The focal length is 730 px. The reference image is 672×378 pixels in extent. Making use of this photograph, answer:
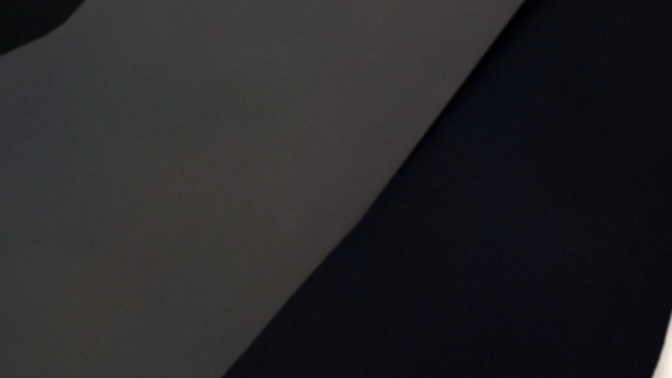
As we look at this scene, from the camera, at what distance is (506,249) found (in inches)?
12.17

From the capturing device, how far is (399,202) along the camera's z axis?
31.8 cm

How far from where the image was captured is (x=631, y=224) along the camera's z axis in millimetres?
313

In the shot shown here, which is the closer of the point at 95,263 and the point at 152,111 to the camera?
the point at 95,263

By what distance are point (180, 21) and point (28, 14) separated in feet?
0.267

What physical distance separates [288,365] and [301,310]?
0.89 inches

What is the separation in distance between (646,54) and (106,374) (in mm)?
281

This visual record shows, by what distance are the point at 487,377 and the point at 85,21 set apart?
9.97 inches

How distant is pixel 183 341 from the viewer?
0.991ft

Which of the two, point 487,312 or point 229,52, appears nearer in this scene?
point 487,312

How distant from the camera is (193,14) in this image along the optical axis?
35.6 cm

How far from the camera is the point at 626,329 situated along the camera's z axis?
0.297 m

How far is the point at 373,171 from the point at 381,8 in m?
0.081

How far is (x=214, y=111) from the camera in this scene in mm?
335

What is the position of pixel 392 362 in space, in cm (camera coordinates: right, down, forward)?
(2.3, 6.9, 29.4)

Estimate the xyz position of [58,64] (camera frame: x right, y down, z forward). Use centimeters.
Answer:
(-13.5, -6.1, 35.7)

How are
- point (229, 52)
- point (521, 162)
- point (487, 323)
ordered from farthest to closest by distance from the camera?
point (229, 52)
point (521, 162)
point (487, 323)

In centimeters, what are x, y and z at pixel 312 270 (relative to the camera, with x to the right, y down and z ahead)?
(-1.0, 3.4, 31.0)

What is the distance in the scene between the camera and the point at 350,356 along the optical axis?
0.296m

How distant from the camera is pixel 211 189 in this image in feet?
1.058

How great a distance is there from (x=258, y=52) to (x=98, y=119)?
81 mm

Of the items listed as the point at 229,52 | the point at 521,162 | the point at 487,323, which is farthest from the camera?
the point at 229,52

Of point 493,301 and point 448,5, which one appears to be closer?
point 493,301
